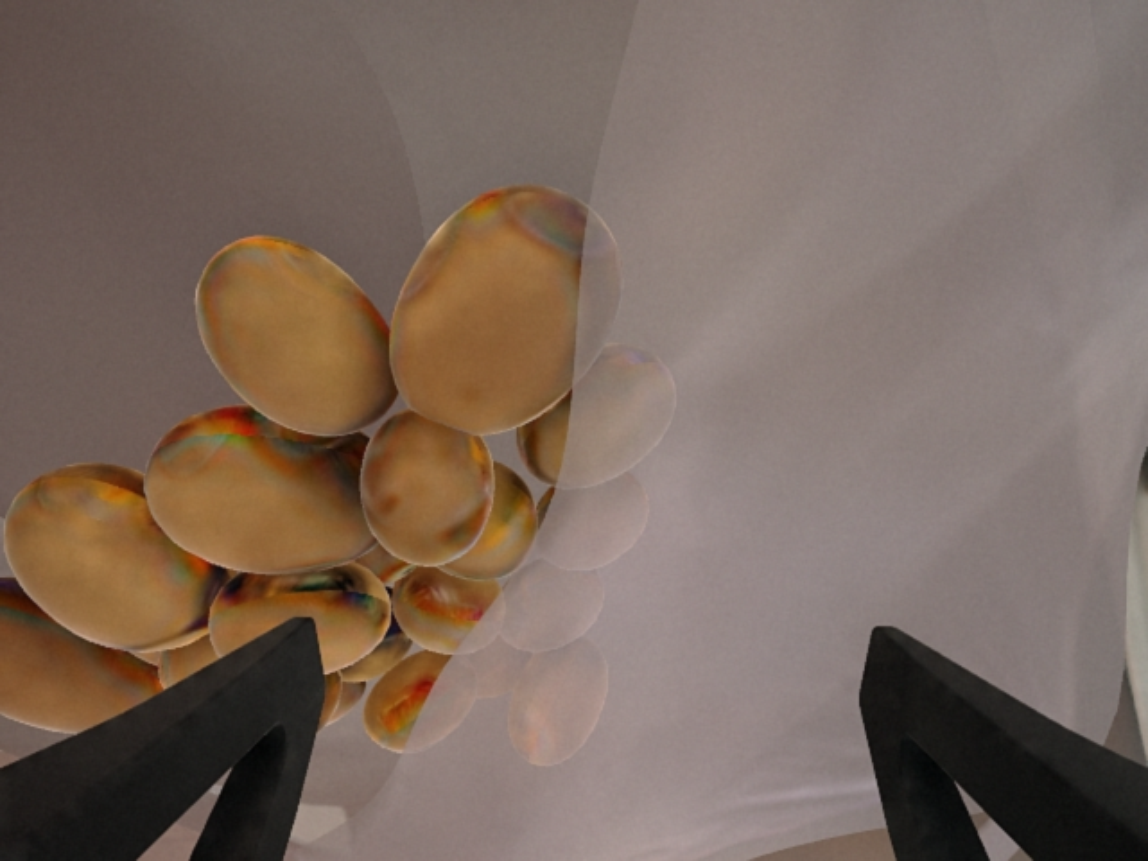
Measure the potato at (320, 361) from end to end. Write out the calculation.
Actual span ≈ 6.3 cm
Endpoints: (215, 256), (378, 419)
Span in pixels = √((378 − 215)² + (419 − 256)²) = 231 px
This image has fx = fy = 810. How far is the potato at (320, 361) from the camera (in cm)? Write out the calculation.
Distance = focal length × actual span ÷ span in pixels = 810 × 6.3 ÷ 231 = 22.1 cm
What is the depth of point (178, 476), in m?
0.238
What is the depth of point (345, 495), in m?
0.246
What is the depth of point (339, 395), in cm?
22.5
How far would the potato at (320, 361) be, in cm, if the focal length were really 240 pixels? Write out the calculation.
Distance = focal length × actual span ÷ span in pixels = 240 × 6.3 ÷ 231 = 6.5 cm
